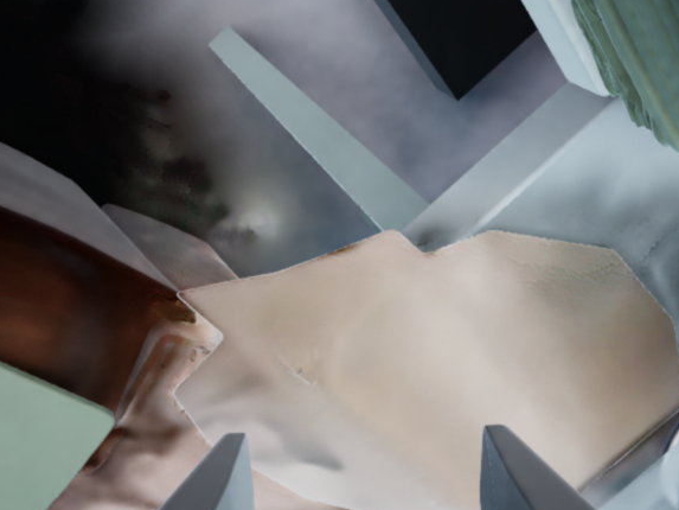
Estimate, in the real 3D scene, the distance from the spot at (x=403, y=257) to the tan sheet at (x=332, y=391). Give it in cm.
7.9 cm
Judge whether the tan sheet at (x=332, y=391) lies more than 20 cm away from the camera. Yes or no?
yes
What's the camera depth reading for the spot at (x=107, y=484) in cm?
66.4 cm
